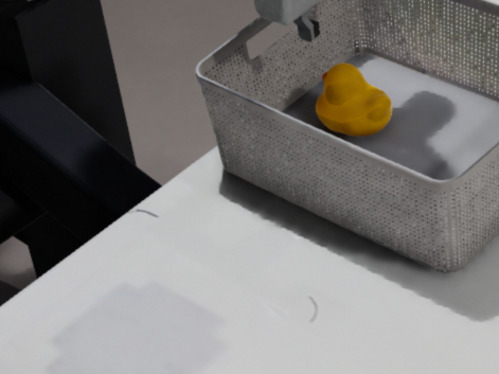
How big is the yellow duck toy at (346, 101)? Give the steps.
Actual size ≈ 8.1 cm
Endpoints: (323, 81), (379, 130)
Apparent size = sqrt((379 - 323)^2 + (130 - 81)^2) = 74 px
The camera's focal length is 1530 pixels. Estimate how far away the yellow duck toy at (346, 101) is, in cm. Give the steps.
Depth = focal length * actual size / apparent size = 1530 * 8.1 / 74 = 167.5 cm
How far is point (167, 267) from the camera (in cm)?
152.5
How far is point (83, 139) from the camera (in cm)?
203.2
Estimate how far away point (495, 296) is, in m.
1.450
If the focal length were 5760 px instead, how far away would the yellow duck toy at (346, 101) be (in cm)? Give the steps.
Depth = focal length * actual size / apparent size = 5760 * 8.1 / 74 = 630.5 cm
